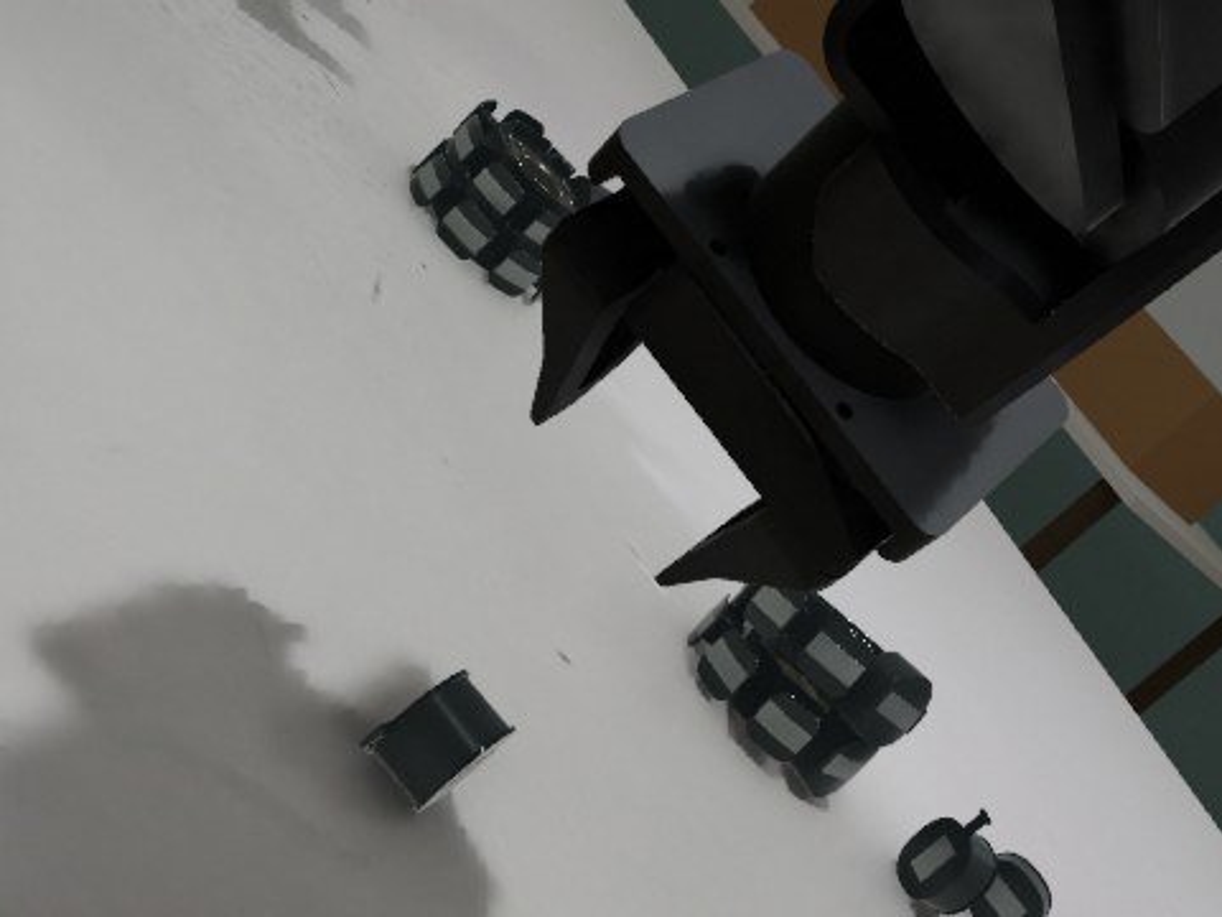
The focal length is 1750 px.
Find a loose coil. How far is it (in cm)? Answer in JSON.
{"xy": [950, 880], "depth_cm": 66.0}
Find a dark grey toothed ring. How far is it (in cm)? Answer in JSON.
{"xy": [520, 156], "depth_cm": 83.9}
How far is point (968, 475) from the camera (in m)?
0.354
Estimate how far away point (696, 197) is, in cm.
34.3
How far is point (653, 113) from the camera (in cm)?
34.7
